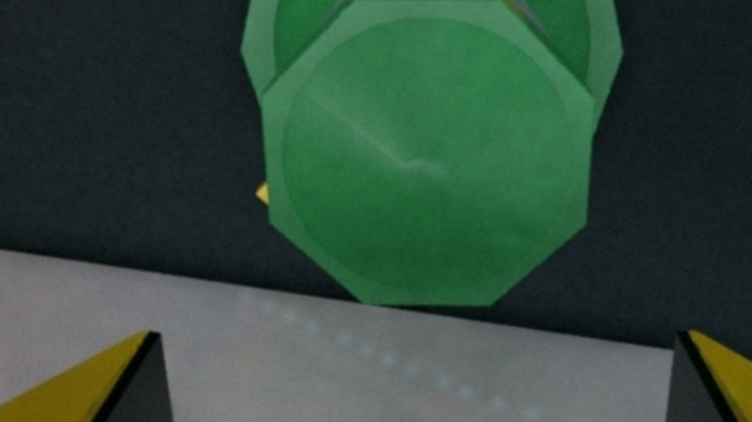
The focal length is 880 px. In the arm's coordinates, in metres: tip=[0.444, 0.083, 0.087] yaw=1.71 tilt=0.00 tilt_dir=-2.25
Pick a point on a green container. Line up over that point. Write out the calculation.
Green container: at (450, 85)
Where the gripper would land: (433, 275)
Error right in the picture ≈ 0.004 m
Error up in the picture ≈ 0.040 m
Picture right, in the arm's axes = (cos(yaw), sin(yaw)) = (cos(1.71), sin(1.71)) = (-0.139, 0.990)
Picture up, in the arm's axes = (-sin(yaw), cos(yaw)) = (-0.990, -0.139)
Move = error right × picture right + error up × picture up = 0.004 × (-0.139, 0.990) + 0.040 × (-0.990, -0.139) = (-0.040, -0.002) m
Target = tip + move = (0.444, 0.083) + (-0.040, -0.002) = (0.404, 0.081) m
Length of the move = √((-0.040)² + (-0.002)²) = 0.040 m
Lined up to begin with (within 0.02 m)? 0.040 ≥ 0.02, so no
